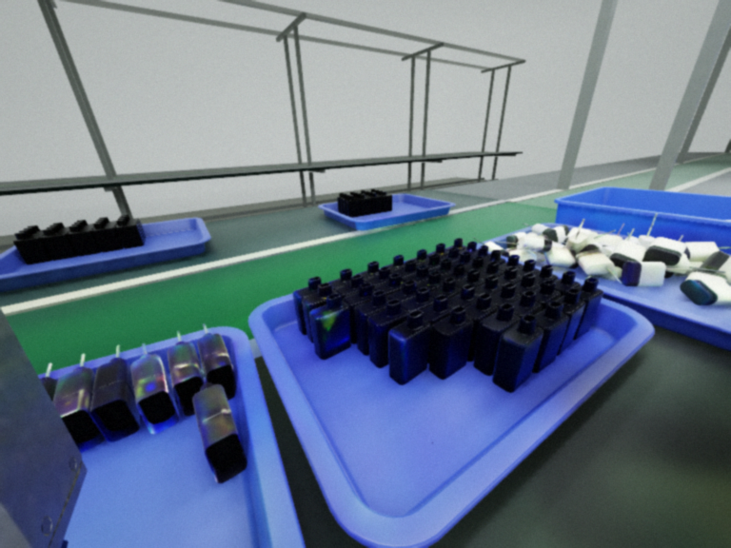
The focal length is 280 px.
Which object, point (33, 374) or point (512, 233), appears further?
point (512, 233)

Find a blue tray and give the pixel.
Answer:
(436, 471)

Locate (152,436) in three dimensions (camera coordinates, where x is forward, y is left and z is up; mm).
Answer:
(245, 184, -141)

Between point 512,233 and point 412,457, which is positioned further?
point 512,233

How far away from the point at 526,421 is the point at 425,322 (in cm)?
11.6

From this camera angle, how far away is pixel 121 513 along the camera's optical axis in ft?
0.634

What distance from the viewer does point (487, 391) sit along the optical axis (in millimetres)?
277

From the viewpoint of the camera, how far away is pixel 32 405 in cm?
9.8

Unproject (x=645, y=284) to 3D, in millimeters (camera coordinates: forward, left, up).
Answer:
(450, -447, -17)

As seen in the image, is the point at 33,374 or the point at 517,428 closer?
the point at 33,374

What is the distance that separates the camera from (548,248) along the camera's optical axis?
1.703ft

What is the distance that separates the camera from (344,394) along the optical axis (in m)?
0.279

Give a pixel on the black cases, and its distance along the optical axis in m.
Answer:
[128,237], 0.714 m

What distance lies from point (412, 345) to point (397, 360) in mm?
21

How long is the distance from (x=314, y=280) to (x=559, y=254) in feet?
1.489

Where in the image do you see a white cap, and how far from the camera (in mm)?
(597, 259), 479 mm

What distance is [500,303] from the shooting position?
318 millimetres

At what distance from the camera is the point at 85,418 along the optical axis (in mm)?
232

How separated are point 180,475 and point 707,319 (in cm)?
54.3

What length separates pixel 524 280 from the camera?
1.138 ft
